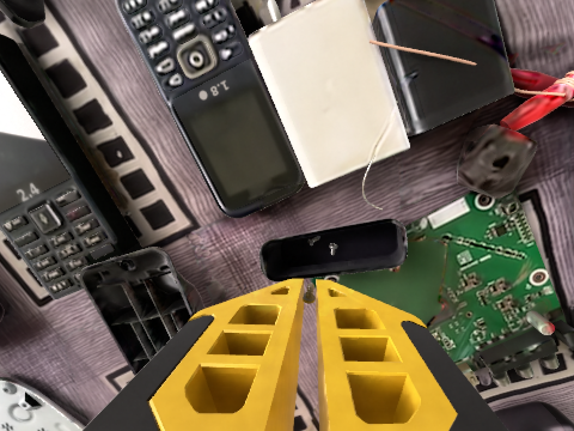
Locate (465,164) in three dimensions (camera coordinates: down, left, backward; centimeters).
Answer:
(-2.6, -9.2, -12.4)

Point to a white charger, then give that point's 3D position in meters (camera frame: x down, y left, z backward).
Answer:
[305,53], at (-0.067, -0.009, -0.107)

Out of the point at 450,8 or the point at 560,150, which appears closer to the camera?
the point at 450,8

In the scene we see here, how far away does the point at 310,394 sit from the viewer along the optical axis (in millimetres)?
185

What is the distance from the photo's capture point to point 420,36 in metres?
0.100

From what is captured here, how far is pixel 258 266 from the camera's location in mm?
166

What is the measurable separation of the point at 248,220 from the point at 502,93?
0.454 feet

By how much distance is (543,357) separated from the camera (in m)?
0.141

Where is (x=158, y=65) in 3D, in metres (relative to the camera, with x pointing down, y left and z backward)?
(-0.070, 0.059, -0.129)

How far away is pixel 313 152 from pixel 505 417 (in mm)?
214

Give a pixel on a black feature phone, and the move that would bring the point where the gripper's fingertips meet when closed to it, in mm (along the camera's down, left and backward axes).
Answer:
[44,208], offset (-30, 134, -57)

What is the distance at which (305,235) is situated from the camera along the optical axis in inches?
4.97

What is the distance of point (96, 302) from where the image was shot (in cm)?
15.6

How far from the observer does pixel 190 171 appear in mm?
155

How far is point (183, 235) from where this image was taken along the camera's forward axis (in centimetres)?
16.6

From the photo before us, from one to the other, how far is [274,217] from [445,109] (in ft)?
0.333

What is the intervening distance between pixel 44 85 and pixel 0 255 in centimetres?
11.1

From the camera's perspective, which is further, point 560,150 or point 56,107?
point 56,107

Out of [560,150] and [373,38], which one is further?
[560,150]
